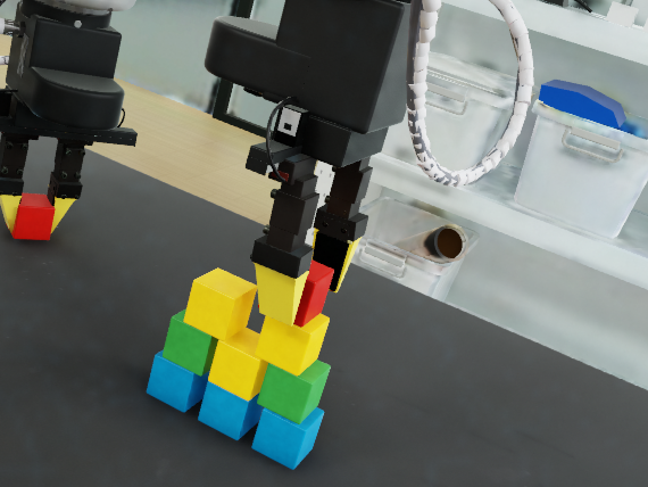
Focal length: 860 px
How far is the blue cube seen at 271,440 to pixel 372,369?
approximately 0.166 m

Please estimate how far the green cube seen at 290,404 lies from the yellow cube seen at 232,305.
approximately 0.068 m

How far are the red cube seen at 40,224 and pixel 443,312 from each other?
approximately 0.374 m

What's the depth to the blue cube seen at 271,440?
approximately 0.519 m

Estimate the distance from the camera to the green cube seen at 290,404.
approximately 0.509 m

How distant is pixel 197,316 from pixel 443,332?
approximately 0.315 m

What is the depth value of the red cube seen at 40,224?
approximately 0.701 m

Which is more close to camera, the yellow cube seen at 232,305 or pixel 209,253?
the yellow cube seen at 232,305

